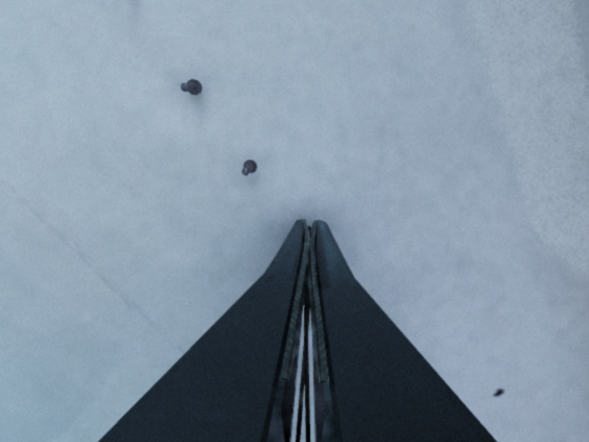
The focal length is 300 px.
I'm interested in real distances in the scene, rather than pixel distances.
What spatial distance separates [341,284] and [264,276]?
1.6 cm

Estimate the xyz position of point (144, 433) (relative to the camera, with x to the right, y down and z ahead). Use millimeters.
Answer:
(-16, 23, 36)

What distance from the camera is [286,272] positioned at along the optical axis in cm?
6.7

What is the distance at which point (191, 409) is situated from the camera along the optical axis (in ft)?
0.125

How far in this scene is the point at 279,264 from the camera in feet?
0.230

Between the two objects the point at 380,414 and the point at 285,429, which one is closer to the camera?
the point at 380,414

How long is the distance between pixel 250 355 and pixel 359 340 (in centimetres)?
1.7

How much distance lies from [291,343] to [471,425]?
2.5cm

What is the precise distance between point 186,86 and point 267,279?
58mm

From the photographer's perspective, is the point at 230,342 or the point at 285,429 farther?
the point at 285,429

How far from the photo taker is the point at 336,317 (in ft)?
0.175

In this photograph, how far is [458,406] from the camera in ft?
0.122

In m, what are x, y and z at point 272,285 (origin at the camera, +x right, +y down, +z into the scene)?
(-0.004, 0.014, 0.062)

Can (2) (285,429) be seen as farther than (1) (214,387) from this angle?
Yes

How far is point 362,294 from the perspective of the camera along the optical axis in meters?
0.060

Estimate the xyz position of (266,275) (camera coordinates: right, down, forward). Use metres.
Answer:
(-0.006, 0.012, 0.066)

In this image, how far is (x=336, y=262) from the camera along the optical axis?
0.236 ft

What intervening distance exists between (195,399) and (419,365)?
0.100ft

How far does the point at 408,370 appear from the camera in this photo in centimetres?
4.2

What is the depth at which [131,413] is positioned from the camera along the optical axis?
0.038 meters
